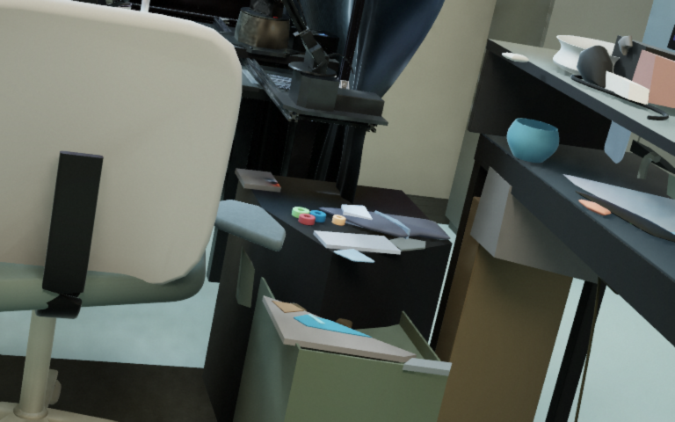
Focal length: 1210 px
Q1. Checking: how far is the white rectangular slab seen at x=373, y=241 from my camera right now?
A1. 2.50 m

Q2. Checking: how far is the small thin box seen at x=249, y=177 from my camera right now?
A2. 2.75 m

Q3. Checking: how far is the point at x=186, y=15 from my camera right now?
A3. 3.34 m

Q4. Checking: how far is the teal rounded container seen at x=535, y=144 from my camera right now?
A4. 2.50 m

